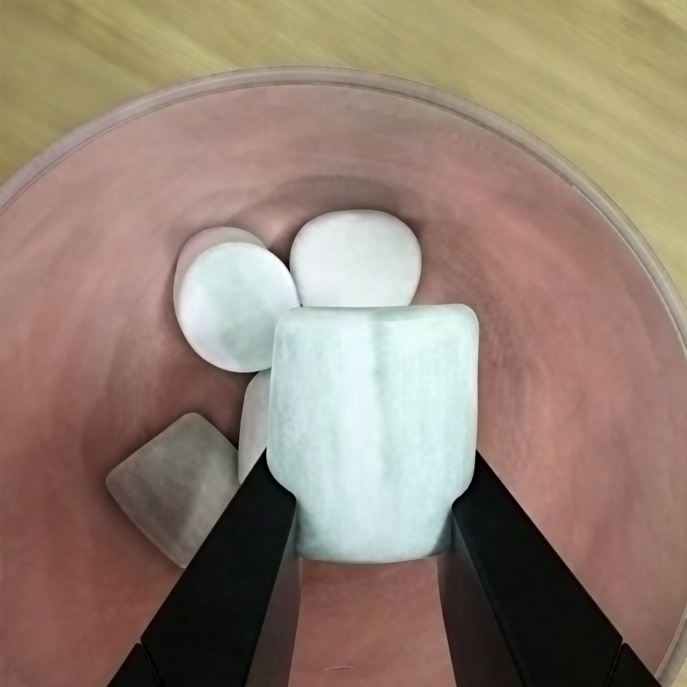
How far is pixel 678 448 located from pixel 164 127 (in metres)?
0.097

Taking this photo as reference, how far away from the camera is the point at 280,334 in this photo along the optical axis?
0.277 ft

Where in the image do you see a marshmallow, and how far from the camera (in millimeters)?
(341, 417), 78 millimeters

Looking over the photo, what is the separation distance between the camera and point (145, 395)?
0.187 metres

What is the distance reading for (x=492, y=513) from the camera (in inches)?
3.14

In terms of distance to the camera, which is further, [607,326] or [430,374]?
[607,326]

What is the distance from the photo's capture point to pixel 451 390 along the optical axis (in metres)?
0.080

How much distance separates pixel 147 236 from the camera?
0.161 m

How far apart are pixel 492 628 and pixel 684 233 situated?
154mm

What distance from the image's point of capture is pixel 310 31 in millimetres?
186

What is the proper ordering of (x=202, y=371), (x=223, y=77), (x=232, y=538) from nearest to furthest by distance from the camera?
1. (x=232, y=538)
2. (x=223, y=77)
3. (x=202, y=371)

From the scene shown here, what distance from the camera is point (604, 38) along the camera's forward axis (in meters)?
0.186

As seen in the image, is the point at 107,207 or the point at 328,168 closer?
the point at 107,207

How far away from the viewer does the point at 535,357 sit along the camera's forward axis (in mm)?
175

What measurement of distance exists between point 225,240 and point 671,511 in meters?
0.104

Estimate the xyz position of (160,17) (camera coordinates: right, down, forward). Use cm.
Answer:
(-4.8, -8.5, 18.7)

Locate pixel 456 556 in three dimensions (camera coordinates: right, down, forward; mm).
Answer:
(13, 24, 81)

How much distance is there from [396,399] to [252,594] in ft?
0.081
